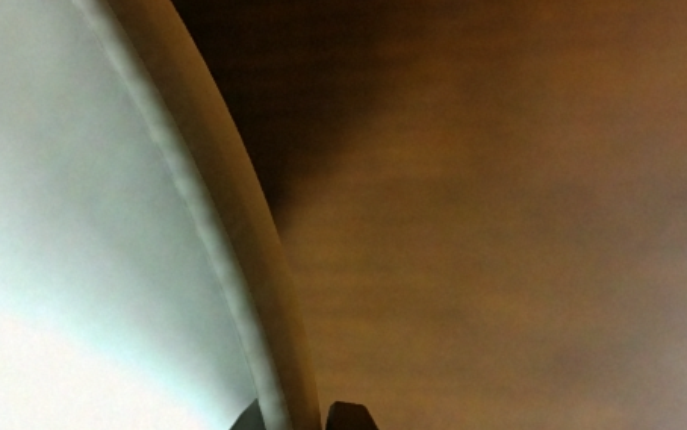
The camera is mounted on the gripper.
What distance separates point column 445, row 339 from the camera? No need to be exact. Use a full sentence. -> From where the picture was taken, point column 445, row 339 is about 13 cm away.
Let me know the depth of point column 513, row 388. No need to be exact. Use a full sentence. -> From the lens, point column 513, row 388 is about 13 cm away.
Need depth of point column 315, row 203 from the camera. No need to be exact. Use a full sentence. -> In this image, the depth of point column 315, row 203 is roughly 12 cm.
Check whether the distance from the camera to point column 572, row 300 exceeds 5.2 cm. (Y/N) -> Y
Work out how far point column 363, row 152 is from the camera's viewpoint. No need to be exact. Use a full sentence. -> From the viewpoint of this photo, point column 363, row 152 is 12 cm away.
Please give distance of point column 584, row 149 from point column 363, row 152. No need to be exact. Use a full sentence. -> Point column 363, row 152 lies at a distance from point column 584, row 149 of about 2 cm.
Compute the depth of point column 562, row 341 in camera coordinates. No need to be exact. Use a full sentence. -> The camera sees point column 562, row 341 at a depth of 12 cm.
